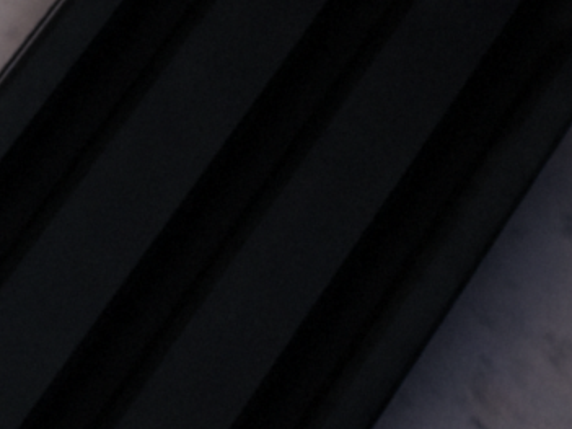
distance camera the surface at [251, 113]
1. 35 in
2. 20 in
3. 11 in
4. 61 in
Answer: 2.
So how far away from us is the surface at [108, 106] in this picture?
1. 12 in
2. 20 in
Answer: 2.
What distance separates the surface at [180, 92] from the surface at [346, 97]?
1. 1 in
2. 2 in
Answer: 1.
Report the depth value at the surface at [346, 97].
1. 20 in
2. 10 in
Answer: 1.
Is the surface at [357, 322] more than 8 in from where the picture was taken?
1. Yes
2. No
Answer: 1.
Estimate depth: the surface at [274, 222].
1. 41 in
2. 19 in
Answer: 2.
